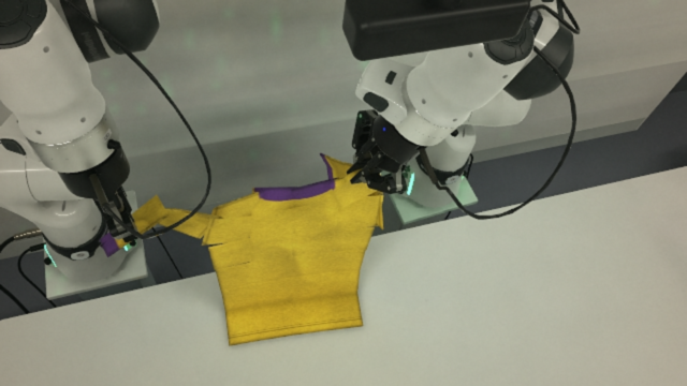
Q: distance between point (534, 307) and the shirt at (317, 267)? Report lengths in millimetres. Around 468 mm.
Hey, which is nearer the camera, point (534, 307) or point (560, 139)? Point (534, 307).
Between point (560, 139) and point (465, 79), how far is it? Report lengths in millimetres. Around 1914 mm.
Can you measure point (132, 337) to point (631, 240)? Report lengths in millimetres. Around 1085 mm.
